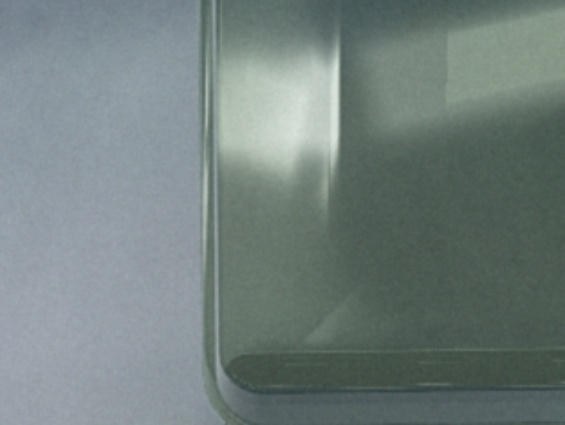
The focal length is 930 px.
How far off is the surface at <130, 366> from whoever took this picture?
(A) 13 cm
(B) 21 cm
A
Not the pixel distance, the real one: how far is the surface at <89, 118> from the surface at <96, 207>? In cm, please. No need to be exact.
1 cm
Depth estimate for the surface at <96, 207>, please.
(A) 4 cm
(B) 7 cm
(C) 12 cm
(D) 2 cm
C
